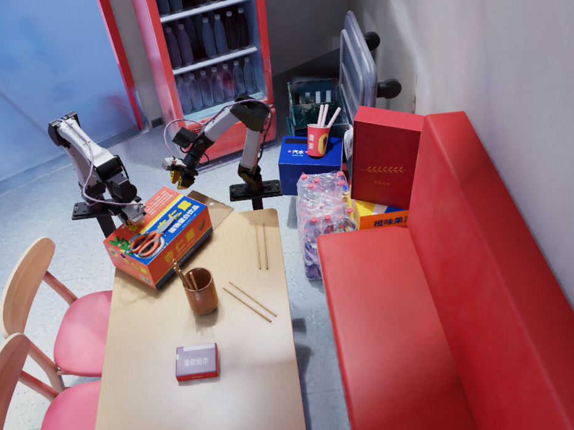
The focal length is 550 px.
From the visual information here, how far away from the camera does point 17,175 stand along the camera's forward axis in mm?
3504

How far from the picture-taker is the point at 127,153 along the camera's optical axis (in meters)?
3.598

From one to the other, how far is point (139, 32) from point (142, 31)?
25.9 cm

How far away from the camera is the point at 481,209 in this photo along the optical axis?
1.679 m

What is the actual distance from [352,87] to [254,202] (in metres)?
0.999

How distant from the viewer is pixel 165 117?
3.545m

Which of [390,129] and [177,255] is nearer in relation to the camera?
[177,255]

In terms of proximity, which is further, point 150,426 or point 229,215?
point 229,215

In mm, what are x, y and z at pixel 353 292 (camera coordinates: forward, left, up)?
(2226, -270, -317)

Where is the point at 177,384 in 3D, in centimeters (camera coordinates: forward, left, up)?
(167.6, 33.5, -51.8)

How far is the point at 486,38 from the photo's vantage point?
70.12 inches

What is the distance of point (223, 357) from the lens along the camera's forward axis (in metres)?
1.729

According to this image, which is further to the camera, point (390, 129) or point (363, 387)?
point (390, 129)

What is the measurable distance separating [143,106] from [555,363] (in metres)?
2.995

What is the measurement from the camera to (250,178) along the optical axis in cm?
211.7

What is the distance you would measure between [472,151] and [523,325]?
0.682 m

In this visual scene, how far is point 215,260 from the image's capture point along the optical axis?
2000 mm
